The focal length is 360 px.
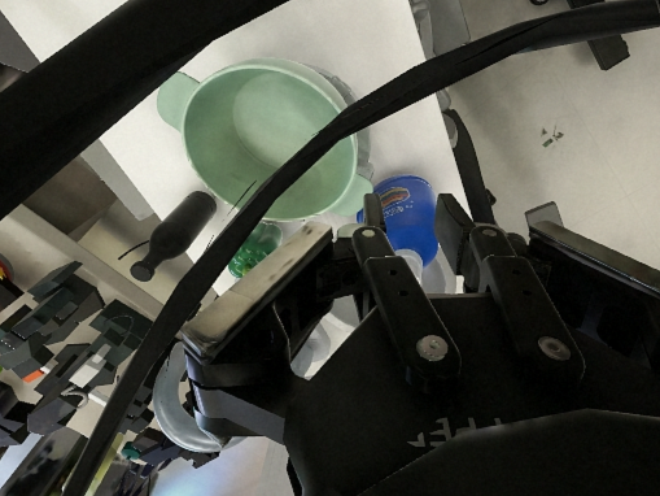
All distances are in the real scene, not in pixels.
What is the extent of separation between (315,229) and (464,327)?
2.19 inches

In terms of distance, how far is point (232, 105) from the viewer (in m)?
0.265

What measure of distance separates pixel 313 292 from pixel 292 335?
16 millimetres

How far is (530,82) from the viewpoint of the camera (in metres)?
1.019

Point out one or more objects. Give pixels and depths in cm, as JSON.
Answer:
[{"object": "dark bottle", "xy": [160, 251], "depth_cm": 29.8}]

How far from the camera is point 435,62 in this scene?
0.064m

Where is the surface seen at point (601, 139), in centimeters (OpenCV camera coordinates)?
(89.8, -36.0, 109.4)

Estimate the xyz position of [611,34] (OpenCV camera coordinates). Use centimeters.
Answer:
(5.4, -4.1, 6.0)

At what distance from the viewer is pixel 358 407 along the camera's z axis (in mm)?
73

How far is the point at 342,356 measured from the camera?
83mm

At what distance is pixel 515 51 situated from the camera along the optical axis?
0.202 ft

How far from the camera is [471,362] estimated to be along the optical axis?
8.0 centimetres

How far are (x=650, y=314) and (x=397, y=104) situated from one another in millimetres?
84

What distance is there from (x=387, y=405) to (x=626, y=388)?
0.049m

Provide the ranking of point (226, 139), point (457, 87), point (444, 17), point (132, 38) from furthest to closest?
point (457, 87), point (444, 17), point (226, 139), point (132, 38)

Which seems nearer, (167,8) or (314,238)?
(167,8)

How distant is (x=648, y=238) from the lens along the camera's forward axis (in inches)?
50.48
